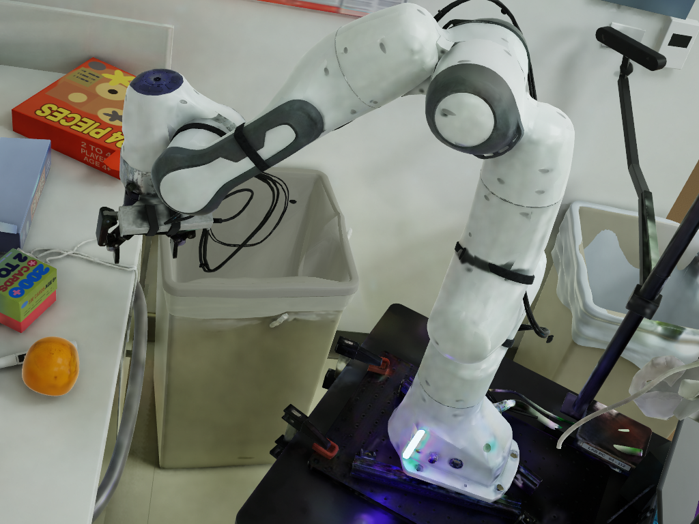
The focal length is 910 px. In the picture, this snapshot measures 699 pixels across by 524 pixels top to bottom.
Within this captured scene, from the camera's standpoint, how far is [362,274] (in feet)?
8.126

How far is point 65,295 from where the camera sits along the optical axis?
1.519m

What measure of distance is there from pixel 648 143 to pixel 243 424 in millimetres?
1210

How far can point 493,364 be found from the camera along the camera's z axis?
1.334m

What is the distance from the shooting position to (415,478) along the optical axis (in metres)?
1.458

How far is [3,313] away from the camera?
1.426 m

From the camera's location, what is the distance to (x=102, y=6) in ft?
6.257

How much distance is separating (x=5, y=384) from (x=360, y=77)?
72.6 centimetres

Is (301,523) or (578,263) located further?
(578,263)

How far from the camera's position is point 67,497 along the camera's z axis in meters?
1.249

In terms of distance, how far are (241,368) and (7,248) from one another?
670 millimetres

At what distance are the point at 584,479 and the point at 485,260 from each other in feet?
1.895

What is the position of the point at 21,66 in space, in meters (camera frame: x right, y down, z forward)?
(-0.716, -0.427, 1.979)

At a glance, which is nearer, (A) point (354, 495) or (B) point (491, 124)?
(B) point (491, 124)

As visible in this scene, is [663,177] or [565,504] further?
[663,177]

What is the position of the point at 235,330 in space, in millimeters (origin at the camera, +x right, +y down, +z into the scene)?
(-248, 149, 1964)

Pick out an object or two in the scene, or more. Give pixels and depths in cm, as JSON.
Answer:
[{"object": "white string", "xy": [101, 260], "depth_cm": 158.9}]

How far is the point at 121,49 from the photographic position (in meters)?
1.965
